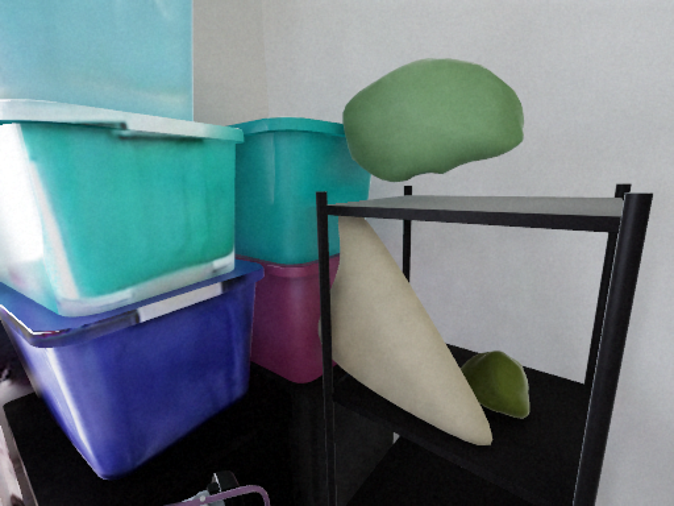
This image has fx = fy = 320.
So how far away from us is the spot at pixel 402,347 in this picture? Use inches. 22.2 in
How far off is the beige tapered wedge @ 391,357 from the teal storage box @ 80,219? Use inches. 20.3 in
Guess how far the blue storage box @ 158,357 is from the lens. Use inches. 21.1 in
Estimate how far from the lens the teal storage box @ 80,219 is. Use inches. 16.9 in
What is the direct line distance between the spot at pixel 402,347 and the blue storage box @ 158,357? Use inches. 16.1 in
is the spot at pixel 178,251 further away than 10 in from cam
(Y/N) Y
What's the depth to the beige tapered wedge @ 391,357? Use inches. 22.7 in
